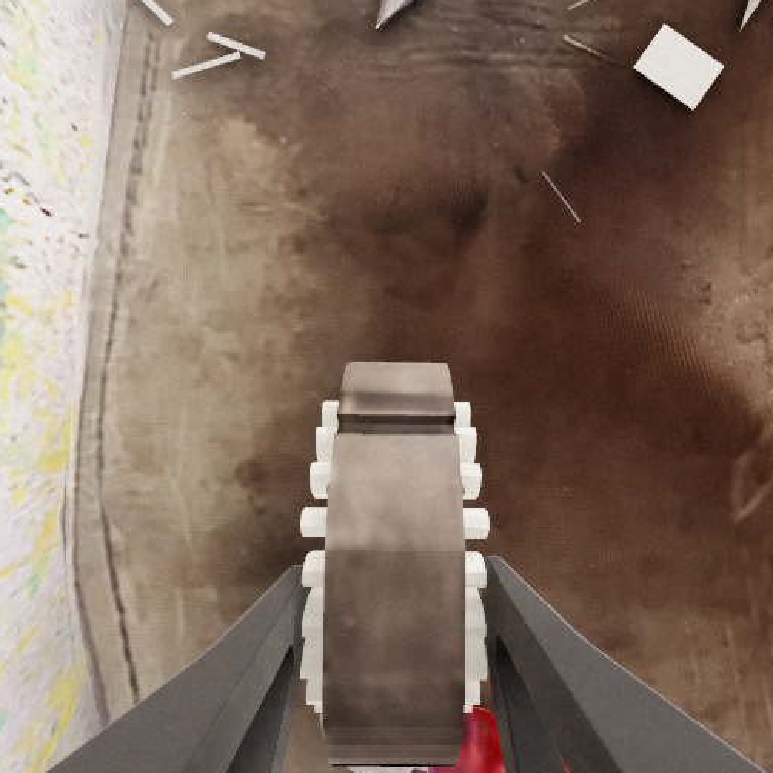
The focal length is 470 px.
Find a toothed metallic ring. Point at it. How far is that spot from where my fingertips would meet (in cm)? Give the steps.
Where the fingertips would meet: pixel (395, 583), depth ≈ 10.3 cm
Toothed metallic ring: pixel (410, 629), depth ≈ 8.8 cm
Forward = object depth − fingertip depth = 8.8 − 10.3 = -1.5 cm
Right of the fingertips ≈ 0.3 cm
Down from the fingertips ≈ 0.0 cm
Total distance = √(forward² + right² + down²) = √((-1.5)² + 0.3² + 0.0²) = 1.5 cm
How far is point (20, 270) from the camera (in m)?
0.160
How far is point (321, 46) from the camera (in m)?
0.192
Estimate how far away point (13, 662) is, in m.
0.161
